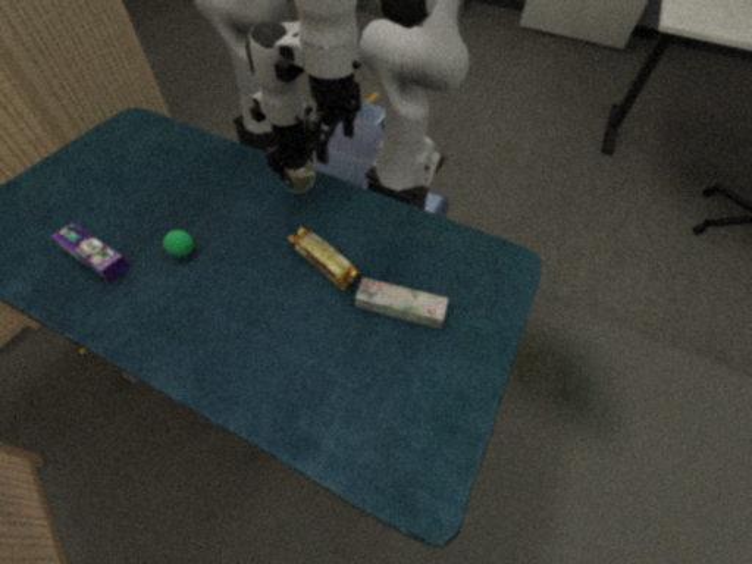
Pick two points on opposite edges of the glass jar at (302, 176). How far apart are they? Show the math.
True size ≈ 9.0 cm
Edges: (283, 183), (315, 173)
Apparent size = √((315 - 283)² + (183 - 173)²) = 34 px
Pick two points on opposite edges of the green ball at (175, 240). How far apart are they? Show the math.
True size ≈ 6.2 cm
Edges: (168, 233), (188, 253)
Apparent size = √((188 - 168)² + (253 - 233)²) = 28 px
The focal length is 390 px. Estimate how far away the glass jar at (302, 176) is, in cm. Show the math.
Distance = focal length · true size / apparent size = 390 · 9.0 / 34 = 103.2 cm
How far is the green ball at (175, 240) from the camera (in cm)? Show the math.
Distance = focal length · true size / apparent size = 390 · 6.2 / 28 = 86.4 cm
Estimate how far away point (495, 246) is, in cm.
100.9
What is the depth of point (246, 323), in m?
0.850
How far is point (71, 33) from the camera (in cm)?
139.4
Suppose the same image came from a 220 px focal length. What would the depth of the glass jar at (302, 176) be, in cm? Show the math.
Distance = focal length · true size / apparent size = 220 · 9.0 / 34 = 58.2 cm
